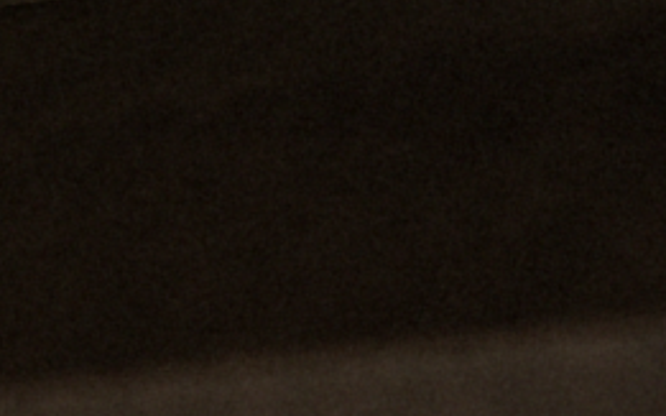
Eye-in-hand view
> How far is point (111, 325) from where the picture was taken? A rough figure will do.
11 centimetres
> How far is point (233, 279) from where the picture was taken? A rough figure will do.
12 centimetres
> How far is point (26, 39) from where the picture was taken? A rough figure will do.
17 centimetres
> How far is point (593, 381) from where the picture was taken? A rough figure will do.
11 centimetres
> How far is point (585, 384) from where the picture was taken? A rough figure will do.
11 centimetres
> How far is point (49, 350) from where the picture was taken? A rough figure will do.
11 centimetres
